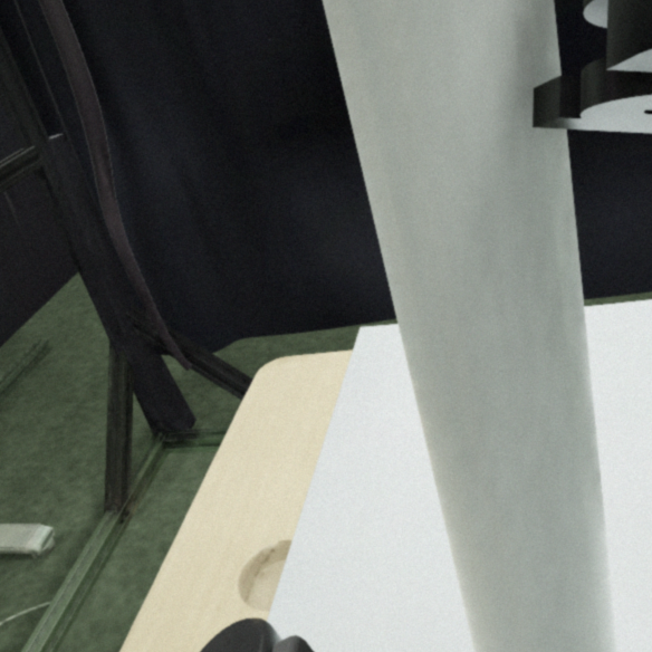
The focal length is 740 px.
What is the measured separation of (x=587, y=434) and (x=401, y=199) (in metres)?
0.038

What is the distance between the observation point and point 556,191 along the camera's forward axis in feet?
0.235

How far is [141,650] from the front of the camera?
1.418 feet

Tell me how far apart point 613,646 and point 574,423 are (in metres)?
0.044

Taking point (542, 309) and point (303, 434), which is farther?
point (303, 434)

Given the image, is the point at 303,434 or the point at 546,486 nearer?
the point at 546,486

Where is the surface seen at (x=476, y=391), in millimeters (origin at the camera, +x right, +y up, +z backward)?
(16, -7, -80)

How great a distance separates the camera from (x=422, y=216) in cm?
7.1

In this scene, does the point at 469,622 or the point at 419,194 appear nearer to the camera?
the point at 419,194

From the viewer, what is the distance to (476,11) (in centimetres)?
6.1

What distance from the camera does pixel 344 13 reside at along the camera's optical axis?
0.065 metres

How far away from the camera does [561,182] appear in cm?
7.2

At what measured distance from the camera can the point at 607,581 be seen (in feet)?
0.333

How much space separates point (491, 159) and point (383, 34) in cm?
1.5

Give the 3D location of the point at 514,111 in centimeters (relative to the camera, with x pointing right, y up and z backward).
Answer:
(1.7, 1.9, -6.5)

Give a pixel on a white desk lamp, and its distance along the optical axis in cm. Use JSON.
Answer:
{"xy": [408, 28], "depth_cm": 6.2}

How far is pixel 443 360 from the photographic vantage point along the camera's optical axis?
8.0 centimetres
